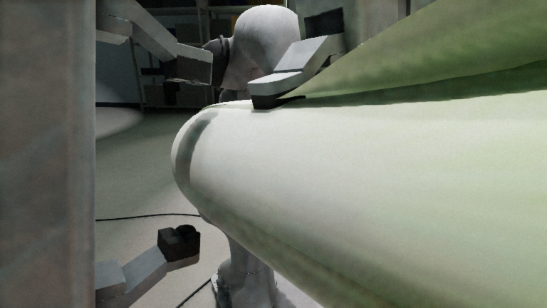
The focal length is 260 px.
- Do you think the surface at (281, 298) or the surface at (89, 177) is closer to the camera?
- The surface at (89, 177)
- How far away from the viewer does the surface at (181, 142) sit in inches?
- 5.1 inches
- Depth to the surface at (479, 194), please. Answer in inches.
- 1.7 inches
